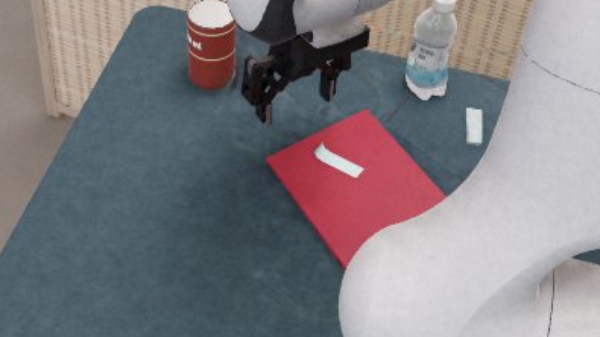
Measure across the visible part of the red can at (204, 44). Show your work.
True size ≈ 6.3 cm
Edge pixels: (188, 44), (235, 44)
Apparent size = 235 − 188 = 47 px
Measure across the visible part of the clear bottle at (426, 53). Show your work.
True size ≈ 5.3 cm
Edge pixels: (410, 50), (447, 57)
Apparent size = √((447 − 410)² + (57 − 50)²) = 38 px
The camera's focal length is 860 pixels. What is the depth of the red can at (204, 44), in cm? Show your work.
Distance from the camera = focal length × true size ÷ apparent size = 860 × 6.3 ÷ 47 = 115.3 cm
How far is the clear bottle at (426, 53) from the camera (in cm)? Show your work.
Distance from the camera = focal length × true size ÷ apparent size = 860 × 5.3 ÷ 38 = 119.9 cm
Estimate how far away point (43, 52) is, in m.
2.031
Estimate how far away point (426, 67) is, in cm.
119.7
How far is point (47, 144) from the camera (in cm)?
210.4
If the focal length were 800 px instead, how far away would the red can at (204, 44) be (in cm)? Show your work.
Distance from the camera = focal length × true size ÷ apparent size = 800 × 6.3 ÷ 47 = 107.2 cm
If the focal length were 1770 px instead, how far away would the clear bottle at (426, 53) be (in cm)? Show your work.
Distance from the camera = focal length × true size ÷ apparent size = 1770 × 5.3 ÷ 38 = 246.9 cm
